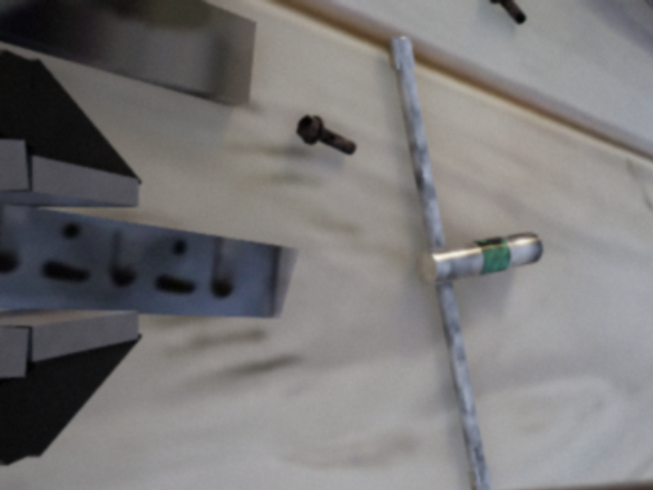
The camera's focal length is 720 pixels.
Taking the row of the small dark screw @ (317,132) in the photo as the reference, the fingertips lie below it.
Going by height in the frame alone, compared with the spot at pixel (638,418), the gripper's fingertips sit higher.
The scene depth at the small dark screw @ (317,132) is 26 cm.
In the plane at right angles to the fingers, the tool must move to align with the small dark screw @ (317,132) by 3 cm to the right and 5 cm up.
